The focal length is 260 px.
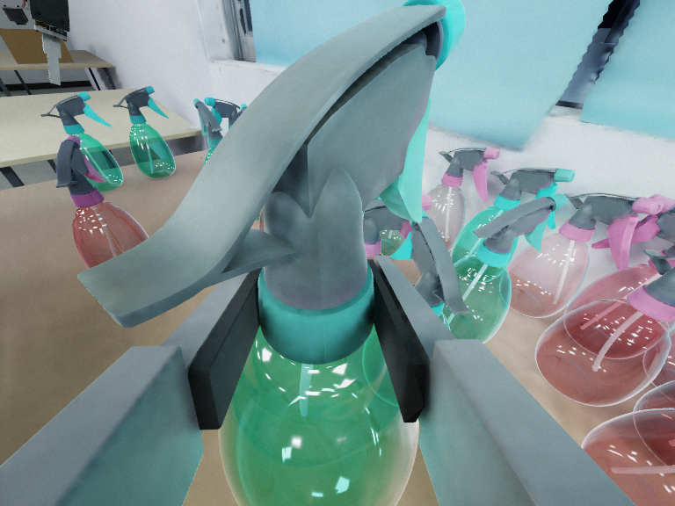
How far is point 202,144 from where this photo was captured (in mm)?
1483

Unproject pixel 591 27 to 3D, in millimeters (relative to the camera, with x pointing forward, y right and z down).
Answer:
(294, 283, -250)

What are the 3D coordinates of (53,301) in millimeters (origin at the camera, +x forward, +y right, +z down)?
(376, -404, 69)

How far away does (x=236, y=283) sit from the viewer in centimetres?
6.3

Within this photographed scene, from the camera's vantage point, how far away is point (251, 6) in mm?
849

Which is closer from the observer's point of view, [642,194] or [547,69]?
[642,194]

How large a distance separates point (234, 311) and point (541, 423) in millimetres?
49

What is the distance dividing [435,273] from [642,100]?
33.1cm

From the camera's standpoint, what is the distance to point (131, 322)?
2.7 centimetres

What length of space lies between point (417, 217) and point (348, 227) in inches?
2.54

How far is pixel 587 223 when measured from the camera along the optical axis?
302mm

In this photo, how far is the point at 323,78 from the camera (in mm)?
39

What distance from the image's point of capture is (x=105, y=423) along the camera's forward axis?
1.00 inches

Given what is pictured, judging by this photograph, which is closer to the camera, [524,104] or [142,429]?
[142,429]

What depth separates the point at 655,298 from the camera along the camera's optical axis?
0.225m

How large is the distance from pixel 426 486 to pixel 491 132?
1.425 feet

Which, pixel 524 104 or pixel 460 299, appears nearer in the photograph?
pixel 460 299
